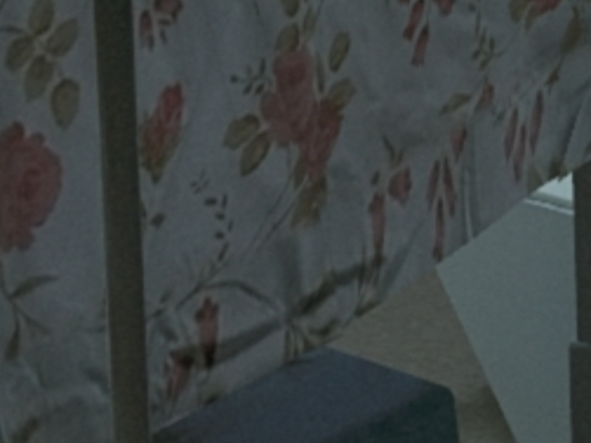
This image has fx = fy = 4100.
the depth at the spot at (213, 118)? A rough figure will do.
7 ft
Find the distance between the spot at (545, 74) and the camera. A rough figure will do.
8 ft
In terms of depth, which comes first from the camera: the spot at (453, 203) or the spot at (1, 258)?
the spot at (1, 258)
